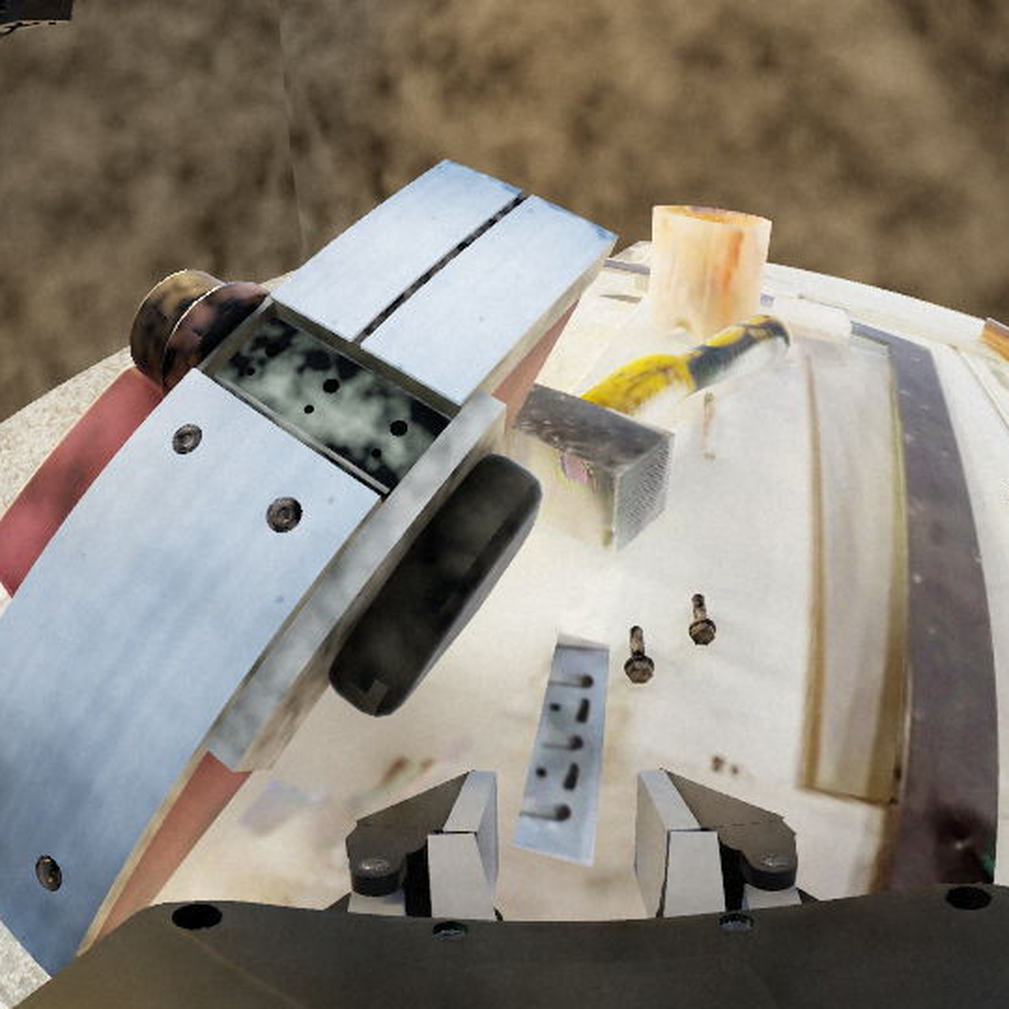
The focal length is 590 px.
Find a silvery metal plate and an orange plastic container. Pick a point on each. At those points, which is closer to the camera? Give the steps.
Silvery metal plate: at (567, 748), depth ~ 18.0 cm
Orange plastic container: at (720, 258), depth ~ 38.3 cm
Comparison: 18.0 < 38.3
Closer: silvery metal plate
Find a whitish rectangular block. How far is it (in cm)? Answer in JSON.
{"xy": [828, 326], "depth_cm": 45.8}
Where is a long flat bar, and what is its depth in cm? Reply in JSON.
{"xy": [950, 748], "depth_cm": 17.2}
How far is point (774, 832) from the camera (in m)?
0.089
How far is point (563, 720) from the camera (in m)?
0.188
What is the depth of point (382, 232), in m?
0.158
